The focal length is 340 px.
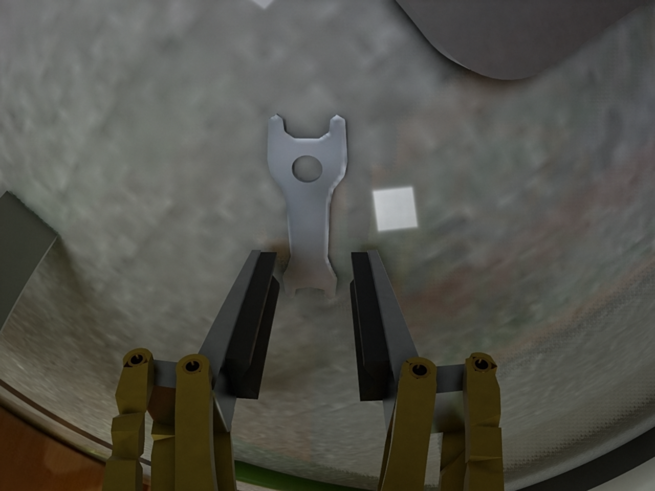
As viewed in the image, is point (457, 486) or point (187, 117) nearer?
point (457, 486)

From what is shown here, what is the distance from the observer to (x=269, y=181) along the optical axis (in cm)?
14.8

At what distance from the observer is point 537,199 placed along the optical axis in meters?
0.150

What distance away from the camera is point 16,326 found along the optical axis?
24.8 cm

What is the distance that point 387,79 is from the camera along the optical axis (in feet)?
0.389

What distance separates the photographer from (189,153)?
139 mm

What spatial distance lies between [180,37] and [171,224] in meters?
0.094

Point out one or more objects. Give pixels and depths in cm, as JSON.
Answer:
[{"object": "flat silver wrench", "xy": [311, 223], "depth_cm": 15.9}]

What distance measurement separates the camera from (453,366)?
8.9 centimetres

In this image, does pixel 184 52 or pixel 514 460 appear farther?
pixel 514 460

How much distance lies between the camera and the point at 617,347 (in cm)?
25.7

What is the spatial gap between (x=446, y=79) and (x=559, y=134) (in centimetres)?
6.4

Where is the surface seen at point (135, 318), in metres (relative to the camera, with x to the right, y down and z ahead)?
(-0.142, 0.054, 0.218)

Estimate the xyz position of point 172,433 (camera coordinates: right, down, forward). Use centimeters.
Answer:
(-5.0, 6.1, 9.0)

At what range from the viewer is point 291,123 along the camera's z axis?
0.430 ft

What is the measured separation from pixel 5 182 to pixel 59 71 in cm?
9.6

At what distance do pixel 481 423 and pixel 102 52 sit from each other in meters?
0.187

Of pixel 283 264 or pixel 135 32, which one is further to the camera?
pixel 283 264
